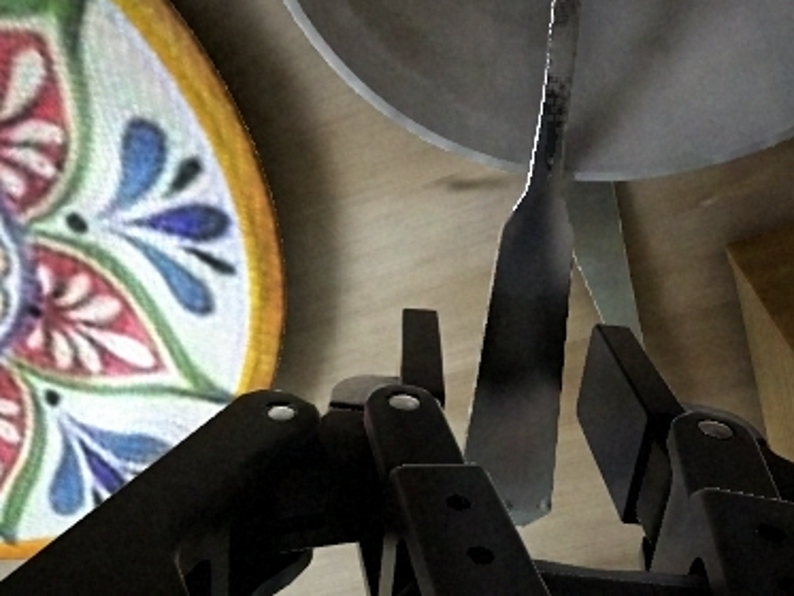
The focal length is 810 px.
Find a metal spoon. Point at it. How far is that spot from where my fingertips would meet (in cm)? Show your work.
Where the fingertips would meet: pixel (505, 358), depth ≈ 16.8 cm
Metal spoon: pixel (526, 388), depth ≈ 17.7 cm
Forward = object depth − fingertip depth = 17.7 − 16.8 = 0.9 cm
Right of the fingertips ≈ 0.7 cm
Down from the fingertips ≈ 0.7 cm
Straight-line distance = √(forward² + right² + down²) = √(0.9² + 0.7² + 0.7²) = 1.3 cm
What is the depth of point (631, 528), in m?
0.29
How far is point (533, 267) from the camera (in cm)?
17.2
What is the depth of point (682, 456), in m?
0.11
